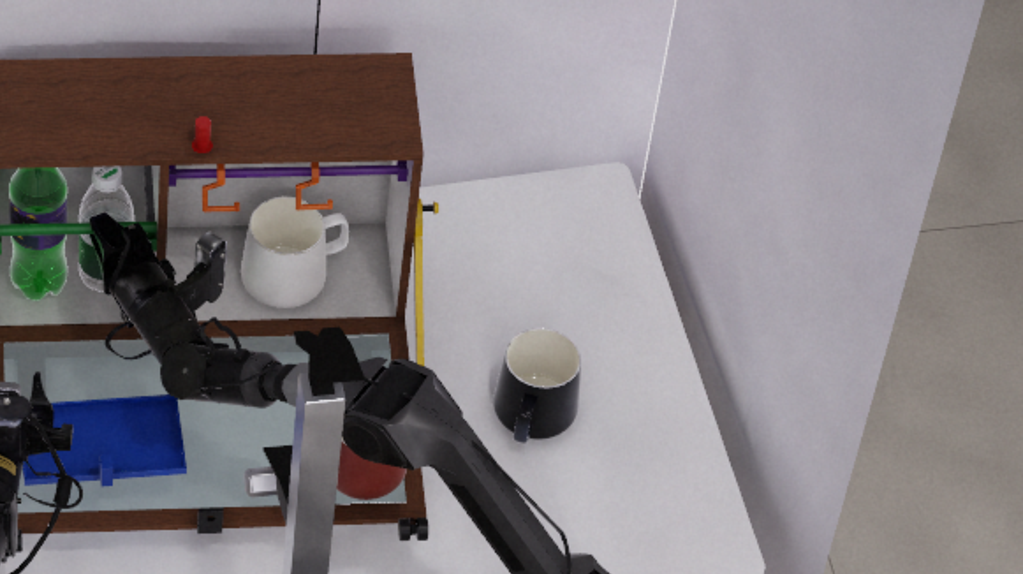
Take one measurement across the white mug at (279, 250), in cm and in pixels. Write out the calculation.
True size ≈ 9.4 cm
Opposite edges: (246, 239), (325, 266)
Apparent size = sqrt((325 - 246)^2 + (266 - 239)^2) = 83 px
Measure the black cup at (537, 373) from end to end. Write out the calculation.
True size ≈ 12.1 cm
Opposite edges: (533, 438), (541, 327)
Apparent size = sqrt((541 - 533)^2 + (438 - 327)^2) = 111 px
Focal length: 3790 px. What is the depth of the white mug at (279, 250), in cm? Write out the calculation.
Distance from the camera = focal length * true size / apparent size = 3790 * 9.4 / 83 = 429.2 cm
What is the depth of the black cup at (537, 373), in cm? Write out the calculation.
Distance from the camera = focal length * true size / apparent size = 3790 * 12.1 / 111 = 413.1 cm
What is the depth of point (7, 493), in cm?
368.6
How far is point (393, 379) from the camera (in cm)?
374.3
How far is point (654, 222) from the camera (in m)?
4.430
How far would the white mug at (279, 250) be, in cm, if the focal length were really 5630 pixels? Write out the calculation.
Distance from the camera = focal length * true size / apparent size = 5630 * 9.4 / 83 = 637.6 cm
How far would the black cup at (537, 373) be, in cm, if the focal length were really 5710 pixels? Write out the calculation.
Distance from the camera = focal length * true size / apparent size = 5710 * 12.1 / 111 = 622.4 cm
